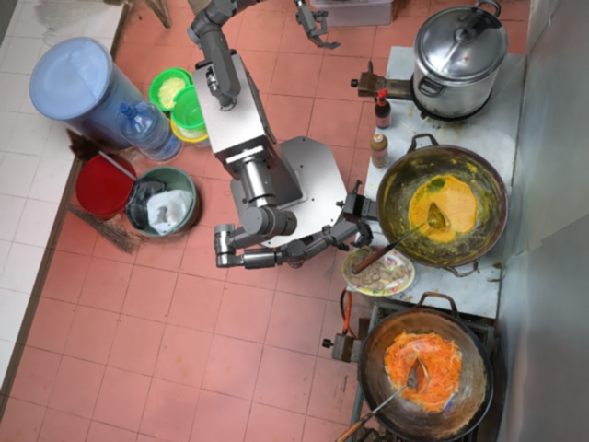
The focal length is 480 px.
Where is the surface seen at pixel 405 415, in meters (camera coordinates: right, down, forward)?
(0.395, 0.694, 1.701)

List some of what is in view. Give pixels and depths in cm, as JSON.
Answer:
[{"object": "wok", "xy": [424, 322], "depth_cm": 175.9}, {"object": "pot lid", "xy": [444, 43], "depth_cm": 176.9}, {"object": "metal spatula", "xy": [415, 369], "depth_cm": 173.8}]

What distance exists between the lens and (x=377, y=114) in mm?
2058

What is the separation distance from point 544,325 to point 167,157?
2.310 metres

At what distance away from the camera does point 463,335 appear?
1.704 metres

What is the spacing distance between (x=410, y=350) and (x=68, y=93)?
2.242 meters

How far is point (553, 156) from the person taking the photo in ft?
5.211

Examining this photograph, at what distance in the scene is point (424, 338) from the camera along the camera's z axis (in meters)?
1.778

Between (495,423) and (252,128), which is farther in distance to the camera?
(495,423)

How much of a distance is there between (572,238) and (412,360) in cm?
73.4

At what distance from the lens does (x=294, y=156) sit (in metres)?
2.422

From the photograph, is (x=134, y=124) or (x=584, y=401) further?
(x=134, y=124)

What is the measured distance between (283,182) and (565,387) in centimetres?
130.0

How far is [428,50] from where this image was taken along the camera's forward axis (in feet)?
5.877

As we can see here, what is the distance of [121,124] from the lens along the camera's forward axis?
8.855 feet

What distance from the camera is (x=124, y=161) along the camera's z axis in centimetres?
282.3

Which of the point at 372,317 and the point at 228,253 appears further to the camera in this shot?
the point at 372,317

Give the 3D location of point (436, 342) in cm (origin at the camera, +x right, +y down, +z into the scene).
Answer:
(52.4, 44.6, 176.0)
